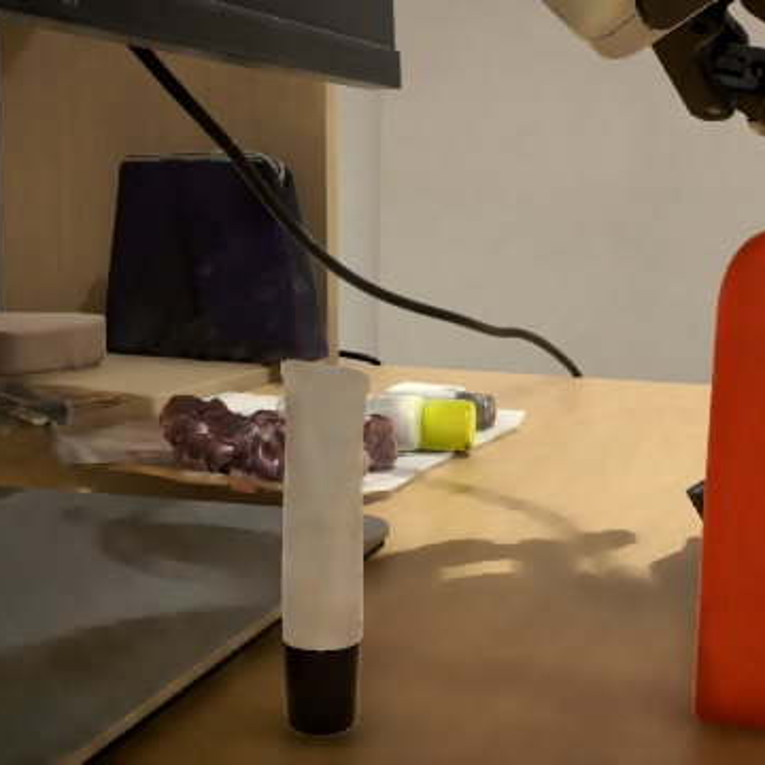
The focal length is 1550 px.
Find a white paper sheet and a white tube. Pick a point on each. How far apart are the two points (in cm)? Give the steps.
White paper sheet: at (103, 447), depth ≈ 68.0 cm
White tube: at (311, 519), depth ≈ 33.8 cm
Offset across the image ≈ 13.3 cm
Depth offset = 68.0 - 33.8 = 34.2 cm
Distance = √(offset across the image² + depth offset²) = √(13.3² + 34.2²) = 36.7 cm
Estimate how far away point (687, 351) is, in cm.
171.3
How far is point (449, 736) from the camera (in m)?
0.349
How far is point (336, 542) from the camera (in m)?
0.337
